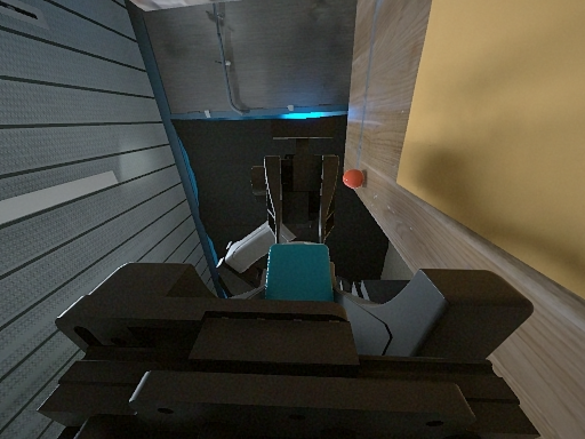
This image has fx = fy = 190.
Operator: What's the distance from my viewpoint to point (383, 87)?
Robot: About 424 mm.
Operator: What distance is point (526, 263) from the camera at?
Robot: About 153 mm.
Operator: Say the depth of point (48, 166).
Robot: About 1037 mm.
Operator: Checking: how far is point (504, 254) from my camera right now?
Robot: About 173 mm.
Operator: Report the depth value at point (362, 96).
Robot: About 568 mm.
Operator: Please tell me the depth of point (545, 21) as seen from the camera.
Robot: About 139 mm.
